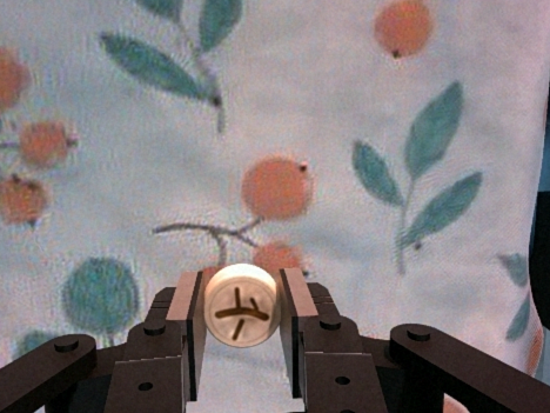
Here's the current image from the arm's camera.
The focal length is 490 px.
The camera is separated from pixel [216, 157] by 199 mm.
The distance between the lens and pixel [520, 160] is 205 mm.
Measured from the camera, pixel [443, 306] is 217 mm away.
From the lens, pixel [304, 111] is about 197 mm away.
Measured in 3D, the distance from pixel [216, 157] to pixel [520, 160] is 122 mm.
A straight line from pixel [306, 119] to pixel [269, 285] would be 76 mm long.
